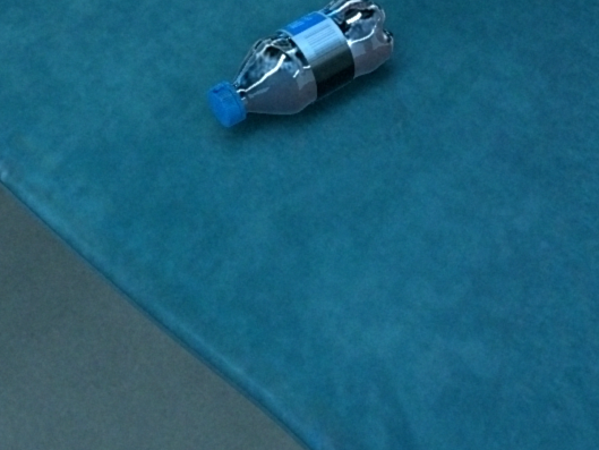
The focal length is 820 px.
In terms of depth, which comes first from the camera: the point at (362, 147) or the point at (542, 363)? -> The point at (542, 363), I think.
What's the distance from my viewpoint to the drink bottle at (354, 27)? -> 60.6 centimeters or so.
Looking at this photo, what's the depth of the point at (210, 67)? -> It's roughly 65.8 centimeters from the lens.
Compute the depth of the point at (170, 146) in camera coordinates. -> Approximately 61.9 centimeters.
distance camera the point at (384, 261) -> 57.5 centimeters or so.
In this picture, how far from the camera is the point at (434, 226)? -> That's 58.9 centimeters.
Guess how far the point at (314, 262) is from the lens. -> Somewhere near 57.3 centimeters.
